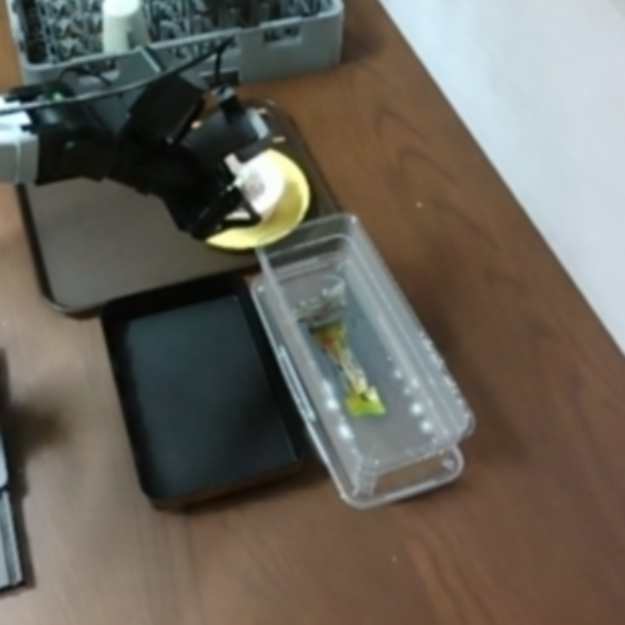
viewer distance to the clear plastic bin at <332, 237> (inches) = 43
measured depth of point <72, 488> (inches) = 38
point <412, 117> farther than point <143, 149> by (inches) = 21
the black bin at <198, 368> depth value (inches) = 41
